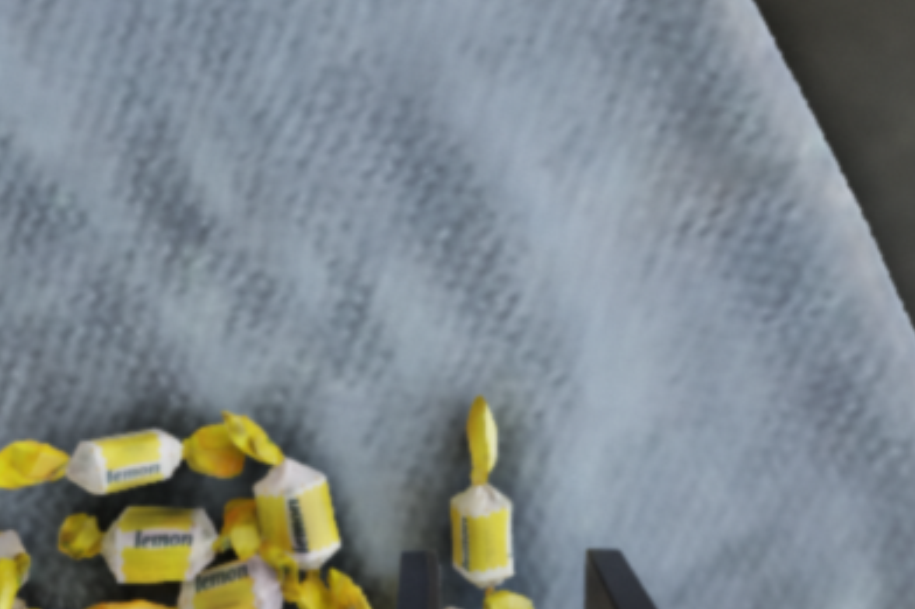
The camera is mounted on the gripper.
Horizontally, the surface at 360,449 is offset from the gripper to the left.
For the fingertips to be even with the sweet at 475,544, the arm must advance 0.020m.
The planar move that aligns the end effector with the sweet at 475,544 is 0.006m left and 0.003m up.
